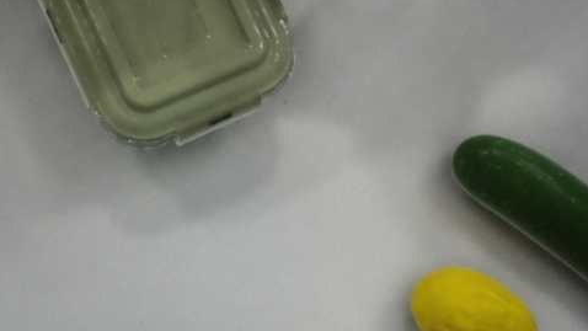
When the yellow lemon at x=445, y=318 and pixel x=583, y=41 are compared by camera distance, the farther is pixel x=583, y=41.
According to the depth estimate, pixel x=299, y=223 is 14.4 inches from the camera.
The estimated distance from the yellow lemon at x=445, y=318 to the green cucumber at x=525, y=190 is 3.1 inches.
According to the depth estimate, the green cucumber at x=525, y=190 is 13.6 inches from the camera.
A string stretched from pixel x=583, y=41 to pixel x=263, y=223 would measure 9.0 inches.
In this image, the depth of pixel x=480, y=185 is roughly 14.0 inches.
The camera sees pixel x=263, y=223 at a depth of 14.2 inches.
